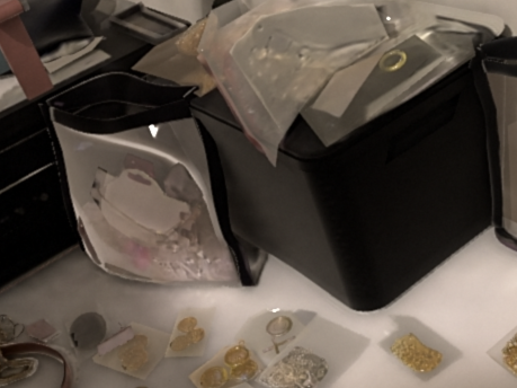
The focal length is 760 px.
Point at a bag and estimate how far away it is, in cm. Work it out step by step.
Position in the image: (401, 55)
Edge pixels: (306, 121), (458, 33)
Size in the image = sqrt((458 - 306)^2 + (121 - 33)^2) = 176 px
True size ≈ 12.3 cm
Depth = focal length * true size / size in the image = 760 * 12.3 / 176 = 53.1 cm
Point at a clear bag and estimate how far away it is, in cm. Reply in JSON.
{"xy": [284, 45], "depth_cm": 55.5}
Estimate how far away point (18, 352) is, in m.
0.671
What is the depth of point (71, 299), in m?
0.721
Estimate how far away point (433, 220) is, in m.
0.586
